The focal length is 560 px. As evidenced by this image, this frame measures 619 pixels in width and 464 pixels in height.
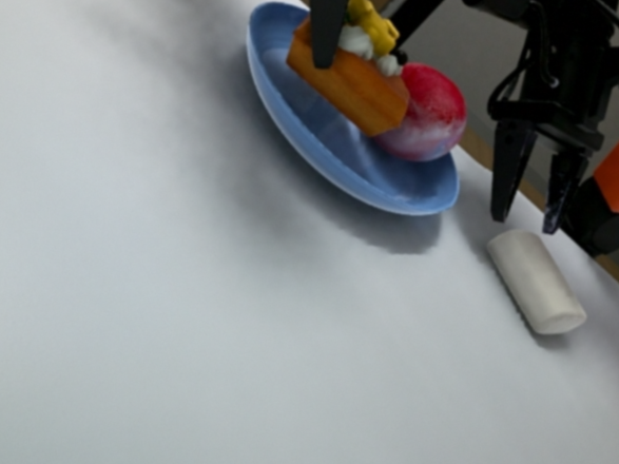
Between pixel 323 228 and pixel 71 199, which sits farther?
pixel 323 228

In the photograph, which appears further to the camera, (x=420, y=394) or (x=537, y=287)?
(x=537, y=287)

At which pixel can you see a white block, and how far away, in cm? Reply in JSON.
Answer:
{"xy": [525, 262], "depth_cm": 43.5}

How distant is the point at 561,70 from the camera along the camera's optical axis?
0.430 m

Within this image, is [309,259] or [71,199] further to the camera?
[309,259]

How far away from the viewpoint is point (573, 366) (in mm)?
440

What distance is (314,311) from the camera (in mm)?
282

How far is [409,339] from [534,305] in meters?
0.153

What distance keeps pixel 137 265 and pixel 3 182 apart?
0.058 m

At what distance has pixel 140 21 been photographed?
33.8cm

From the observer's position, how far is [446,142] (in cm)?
41.1

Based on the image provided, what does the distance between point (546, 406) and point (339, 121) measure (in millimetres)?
249

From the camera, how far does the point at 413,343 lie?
0.320 meters

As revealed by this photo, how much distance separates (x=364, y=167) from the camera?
0.405 meters

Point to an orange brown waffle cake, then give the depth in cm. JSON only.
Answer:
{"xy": [383, 101], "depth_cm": 35.4}

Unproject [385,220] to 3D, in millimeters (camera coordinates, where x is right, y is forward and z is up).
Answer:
(53, 385, 8)

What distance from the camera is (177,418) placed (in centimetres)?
20.0

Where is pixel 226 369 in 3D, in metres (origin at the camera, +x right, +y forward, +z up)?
(-0.034, 0.226, -0.056)

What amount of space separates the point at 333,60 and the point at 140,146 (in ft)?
0.451
